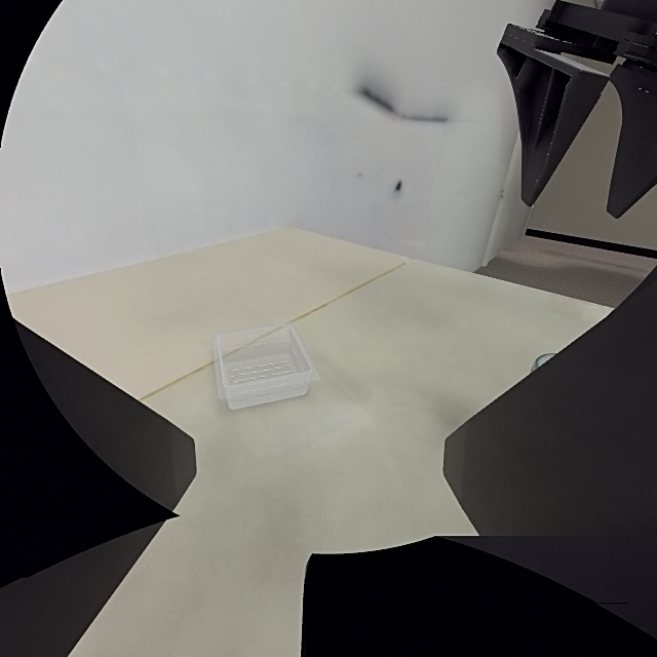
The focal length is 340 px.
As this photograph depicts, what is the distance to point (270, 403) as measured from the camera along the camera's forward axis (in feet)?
1.160

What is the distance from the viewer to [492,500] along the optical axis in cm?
7.3

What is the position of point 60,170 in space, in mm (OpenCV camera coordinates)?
(-453, -266, 569)

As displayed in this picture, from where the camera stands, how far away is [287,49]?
0.821m

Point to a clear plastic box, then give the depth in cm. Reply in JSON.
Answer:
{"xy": [269, 366], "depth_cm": 40.5}

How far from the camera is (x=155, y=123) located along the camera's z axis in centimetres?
65.5

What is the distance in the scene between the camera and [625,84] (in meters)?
0.259

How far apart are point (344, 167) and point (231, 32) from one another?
50.4 cm

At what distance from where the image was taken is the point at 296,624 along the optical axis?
0.645 ft

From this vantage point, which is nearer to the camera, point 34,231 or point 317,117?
point 34,231

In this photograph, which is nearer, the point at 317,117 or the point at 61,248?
the point at 61,248

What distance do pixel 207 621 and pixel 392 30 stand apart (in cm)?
146.6

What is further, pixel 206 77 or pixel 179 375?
pixel 206 77

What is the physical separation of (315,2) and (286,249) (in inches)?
24.62

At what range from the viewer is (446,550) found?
0.049ft

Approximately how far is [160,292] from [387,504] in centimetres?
50.3

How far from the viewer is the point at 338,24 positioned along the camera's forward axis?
2.989ft

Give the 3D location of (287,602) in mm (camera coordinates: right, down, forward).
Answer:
(-25, 167, 206)
